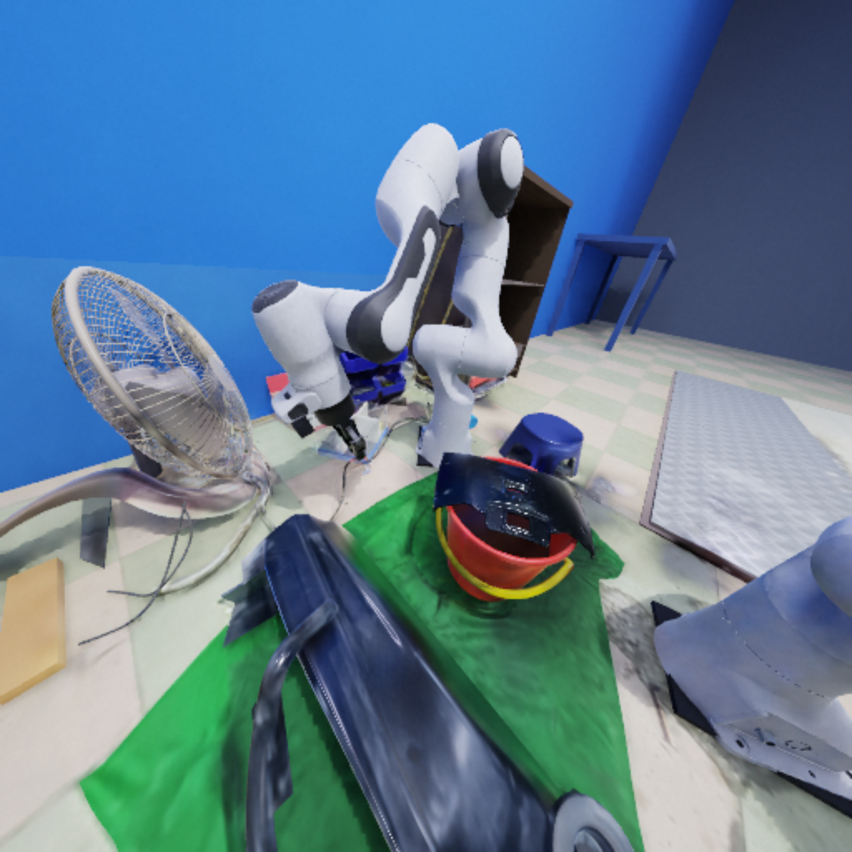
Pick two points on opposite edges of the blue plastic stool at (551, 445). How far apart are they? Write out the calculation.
Physical size ≈ 20.4 cm
Opposite edges: (514, 430), (580, 457)
Size in the image = √((580 − 514)² + (457 − 430)²) = 71 px
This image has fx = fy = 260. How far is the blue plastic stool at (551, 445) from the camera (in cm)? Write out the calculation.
Distance from the camera = focal length × physical size ÷ size in the image = 260 × 20.4 ÷ 71 = 74.7 cm
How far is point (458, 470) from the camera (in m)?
0.463
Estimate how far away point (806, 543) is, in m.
0.667
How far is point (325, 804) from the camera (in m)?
0.289
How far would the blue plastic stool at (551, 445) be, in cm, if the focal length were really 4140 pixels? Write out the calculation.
Distance from the camera = focal length × physical size ÷ size in the image = 4140 × 20.4 ÷ 71 = 1189.5 cm
